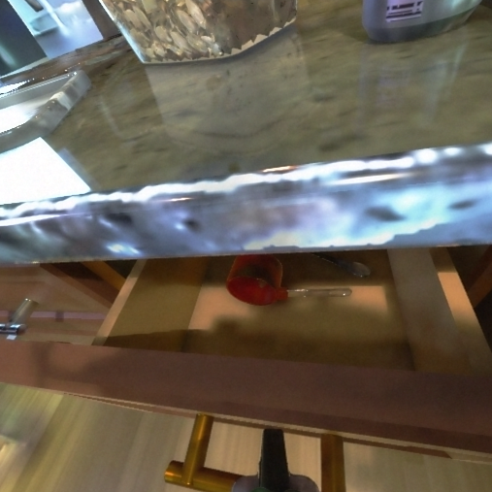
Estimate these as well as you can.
Judging by the wrist camera, the tool tip reaches alignment with the red measuring cup at (259, 266) by moving up.
Judging by the wrist camera, the tool tip reaches alignment with the point at (410, 263) by moving up.
Judging by the wrist camera, the tool tip reaches alignment with the point at (201, 41) by moving up.
Ignoring sideways offset, the red measuring cup at (259, 266) is ahead of the fingertips along the tool axis by 3 inches.
To line the gripper up with the point at (410, 263), it needs to move 4 inches right.
